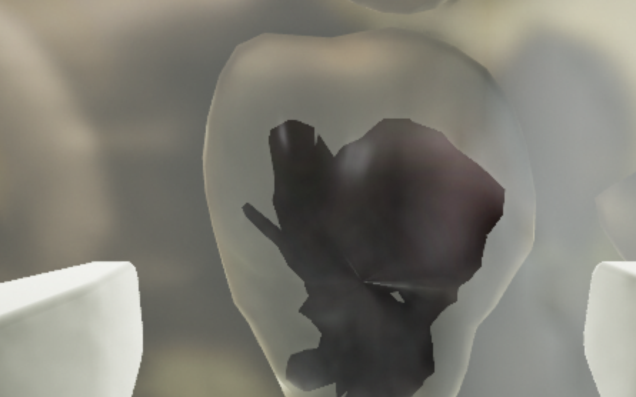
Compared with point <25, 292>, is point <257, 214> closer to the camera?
No.
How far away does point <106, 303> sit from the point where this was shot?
Roughly 2.8 in.
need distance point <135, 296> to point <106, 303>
Roughly 0.4 in.
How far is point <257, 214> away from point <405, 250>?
Roughly 0.6 in.
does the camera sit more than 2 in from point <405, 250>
Yes.
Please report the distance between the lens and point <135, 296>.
Roughly 3.2 in.
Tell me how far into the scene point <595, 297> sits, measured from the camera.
Roughly 3.2 in.
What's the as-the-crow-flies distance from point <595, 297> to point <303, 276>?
Roughly 1.2 in.
